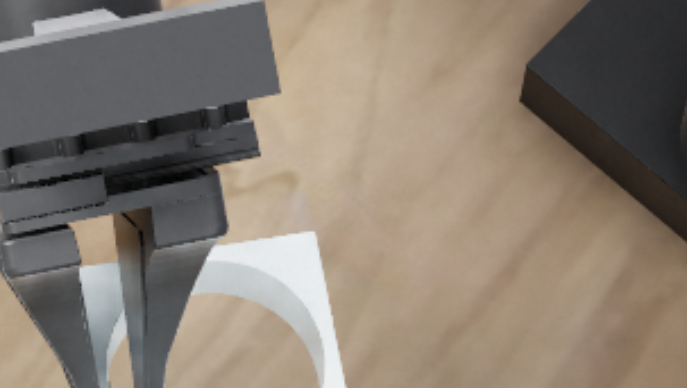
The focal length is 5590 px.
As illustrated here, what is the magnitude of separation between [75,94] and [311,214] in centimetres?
31.9

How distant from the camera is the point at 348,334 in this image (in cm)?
175.5

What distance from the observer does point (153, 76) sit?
4.794ft

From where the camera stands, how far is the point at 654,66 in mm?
1763

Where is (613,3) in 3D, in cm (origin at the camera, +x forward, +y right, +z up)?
(177.1, 8.5, 6.0)

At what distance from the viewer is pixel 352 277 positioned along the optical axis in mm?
1762

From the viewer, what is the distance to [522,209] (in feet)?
5.820

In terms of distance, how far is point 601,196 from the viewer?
177.7 cm

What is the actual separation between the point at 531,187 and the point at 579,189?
0.050 ft

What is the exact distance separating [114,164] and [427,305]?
0.269 metres

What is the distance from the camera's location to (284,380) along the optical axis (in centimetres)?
174.8

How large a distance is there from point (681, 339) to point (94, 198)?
0.307 m

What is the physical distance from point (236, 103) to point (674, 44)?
0.899ft

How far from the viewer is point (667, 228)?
1774mm

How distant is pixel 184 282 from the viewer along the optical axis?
1557mm

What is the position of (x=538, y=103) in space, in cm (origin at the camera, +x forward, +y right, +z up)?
(177.7, 6.2, 2.9)

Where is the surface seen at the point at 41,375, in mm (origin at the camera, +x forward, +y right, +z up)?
(1745, -94, -57)

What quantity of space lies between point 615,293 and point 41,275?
294 millimetres
